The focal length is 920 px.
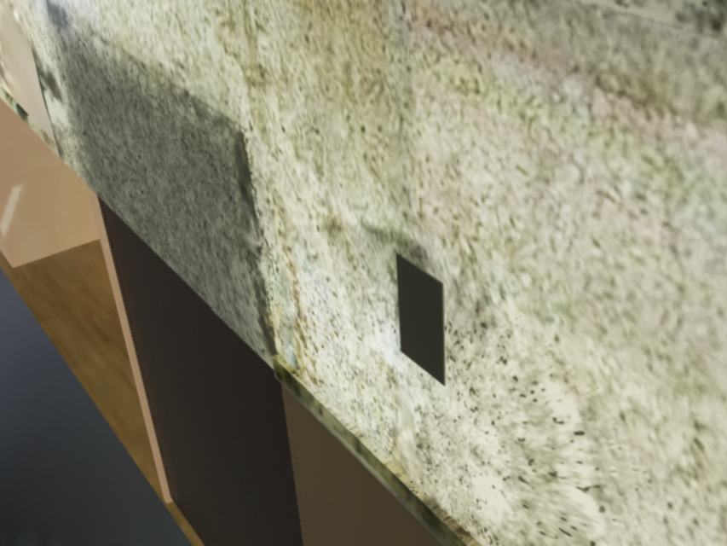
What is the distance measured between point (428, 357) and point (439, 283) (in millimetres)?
100

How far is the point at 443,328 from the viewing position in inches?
33.99

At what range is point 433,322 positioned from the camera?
87.5 centimetres

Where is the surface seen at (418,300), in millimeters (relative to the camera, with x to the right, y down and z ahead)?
(53, 27, 885)

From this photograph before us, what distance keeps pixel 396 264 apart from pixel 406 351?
0.100m

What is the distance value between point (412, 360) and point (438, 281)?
0.415 feet

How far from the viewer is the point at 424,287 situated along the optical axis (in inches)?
34.07

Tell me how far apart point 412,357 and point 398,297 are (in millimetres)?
66

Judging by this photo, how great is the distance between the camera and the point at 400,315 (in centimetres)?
92.6

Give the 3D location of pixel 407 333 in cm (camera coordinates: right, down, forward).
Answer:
(4.5, 6.2, 92.6)

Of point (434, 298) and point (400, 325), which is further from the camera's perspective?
point (400, 325)

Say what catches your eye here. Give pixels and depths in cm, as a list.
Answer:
- dark rectangular plate (429, 338): 89.1 cm

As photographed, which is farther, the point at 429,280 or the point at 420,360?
the point at 420,360

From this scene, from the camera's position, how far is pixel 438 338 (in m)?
0.877

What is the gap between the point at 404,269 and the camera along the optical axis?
886mm

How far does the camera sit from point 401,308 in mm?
920

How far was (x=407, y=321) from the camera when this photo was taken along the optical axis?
917mm
